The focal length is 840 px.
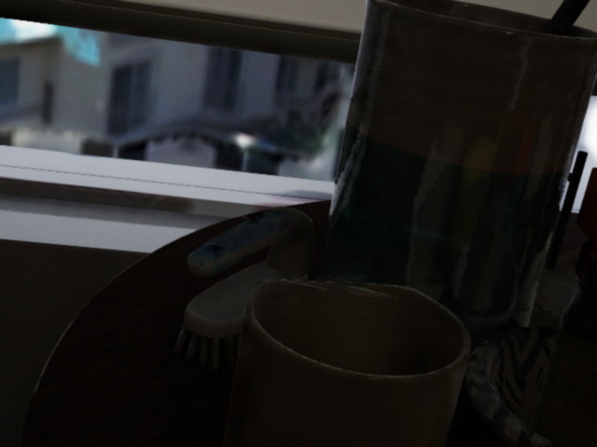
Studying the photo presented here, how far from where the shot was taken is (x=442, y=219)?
0.43m

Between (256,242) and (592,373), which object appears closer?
(592,373)

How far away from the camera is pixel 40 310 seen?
1049 millimetres

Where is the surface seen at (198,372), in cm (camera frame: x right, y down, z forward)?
(-5.2, 7.7, 43.4)

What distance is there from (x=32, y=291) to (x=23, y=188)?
0.17 metres

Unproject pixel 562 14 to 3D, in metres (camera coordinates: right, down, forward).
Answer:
(0.151, -0.120, 0.479)

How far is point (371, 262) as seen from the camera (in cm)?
45.4

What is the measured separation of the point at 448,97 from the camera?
0.41 meters

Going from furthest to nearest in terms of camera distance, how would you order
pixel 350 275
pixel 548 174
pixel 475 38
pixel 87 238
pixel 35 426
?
pixel 87 238, pixel 350 275, pixel 548 174, pixel 475 38, pixel 35 426

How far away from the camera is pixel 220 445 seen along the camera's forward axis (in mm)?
380

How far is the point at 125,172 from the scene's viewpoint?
123.3cm

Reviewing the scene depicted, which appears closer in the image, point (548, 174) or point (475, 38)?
point (475, 38)

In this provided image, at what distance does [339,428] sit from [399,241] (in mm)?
194

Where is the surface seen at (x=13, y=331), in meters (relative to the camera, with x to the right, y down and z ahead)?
(-0.359, 0.136, 1.056)

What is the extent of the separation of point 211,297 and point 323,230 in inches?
8.28

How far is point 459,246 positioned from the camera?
43.4 centimetres

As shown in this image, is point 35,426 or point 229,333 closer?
point 35,426

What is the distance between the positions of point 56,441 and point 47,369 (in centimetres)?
5.9

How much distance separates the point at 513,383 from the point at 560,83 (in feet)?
0.51

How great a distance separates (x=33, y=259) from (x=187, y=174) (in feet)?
1.03

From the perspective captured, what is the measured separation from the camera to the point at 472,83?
1.330 feet

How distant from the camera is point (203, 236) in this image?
60.6 cm

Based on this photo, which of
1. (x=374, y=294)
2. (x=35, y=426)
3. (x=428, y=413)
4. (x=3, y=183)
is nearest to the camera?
(x=428, y=413)
